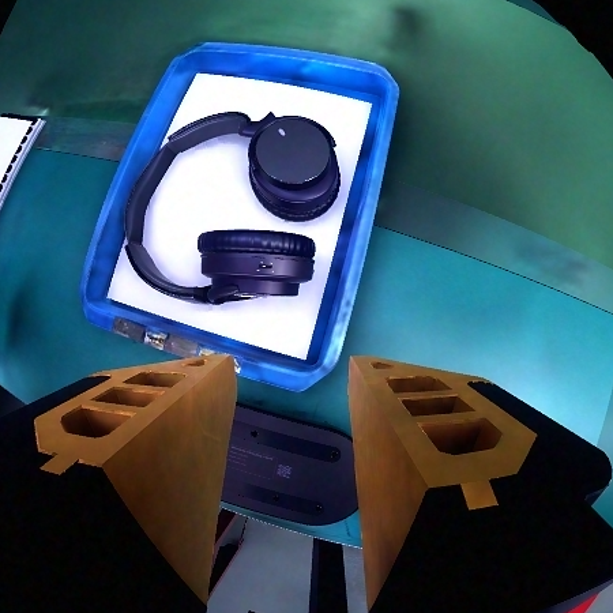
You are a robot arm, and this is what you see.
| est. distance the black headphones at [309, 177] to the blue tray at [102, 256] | 21.0 centimeters |
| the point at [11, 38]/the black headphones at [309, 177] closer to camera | the black headphones at [309, 177] |
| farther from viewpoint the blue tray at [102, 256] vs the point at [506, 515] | the blue tray at [102, 256] |
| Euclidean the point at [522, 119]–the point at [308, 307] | 33.1 centimeters |
